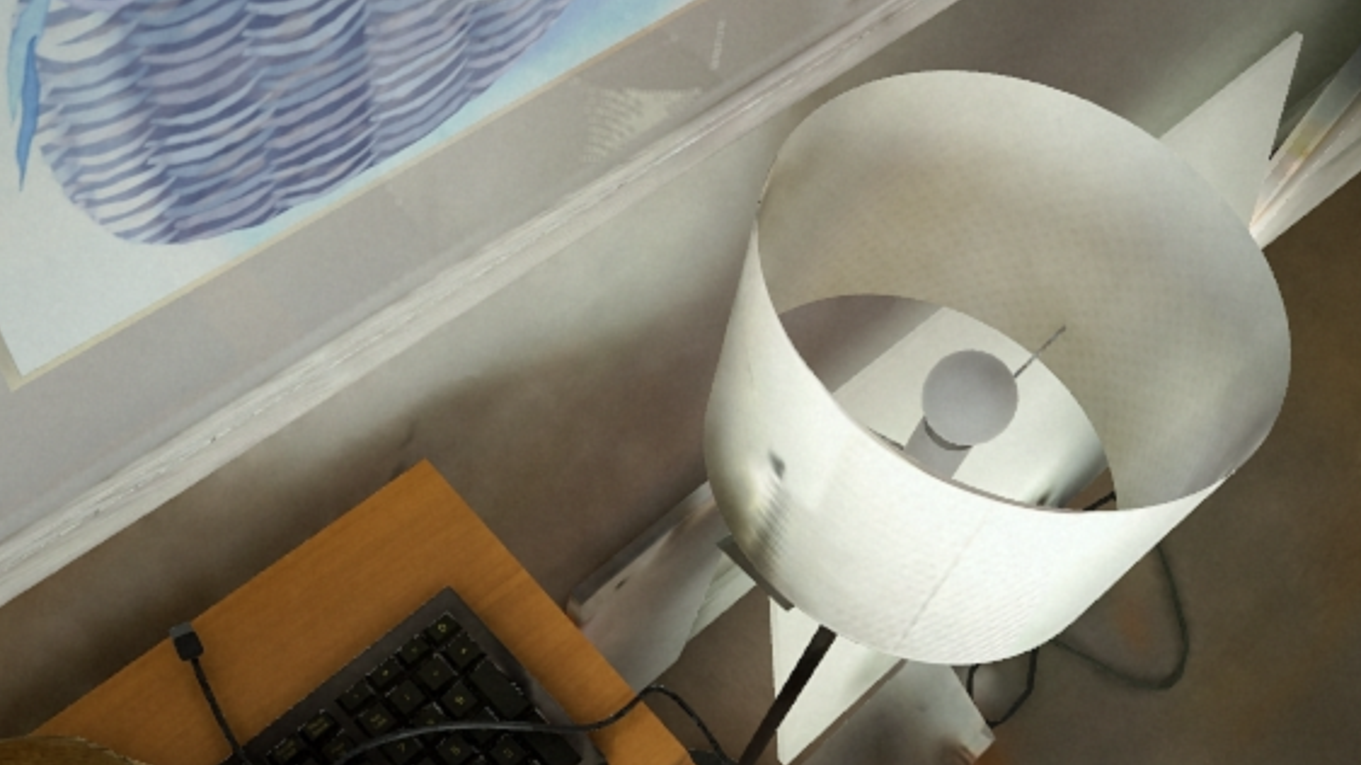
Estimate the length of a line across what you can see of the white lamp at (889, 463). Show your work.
True size ≈ 29.7 cm
Endpoints: (734, 298), (1051, 636)
Size in the image = √((1051 − 734)² + (636 − 298)²) = 463 px
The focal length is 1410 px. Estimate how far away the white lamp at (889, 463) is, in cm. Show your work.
Distance from the camera = focal length × true size / size in the image = 1410 × 29.7 / 463 = 90.4 cm
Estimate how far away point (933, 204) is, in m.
1.00
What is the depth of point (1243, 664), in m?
2.16
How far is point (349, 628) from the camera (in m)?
0.76
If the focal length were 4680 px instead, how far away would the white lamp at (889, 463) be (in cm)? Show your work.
Distance from the camera = focal length × true size / size in the image = 4680 × 29.7 / 463 = 300.2 cm
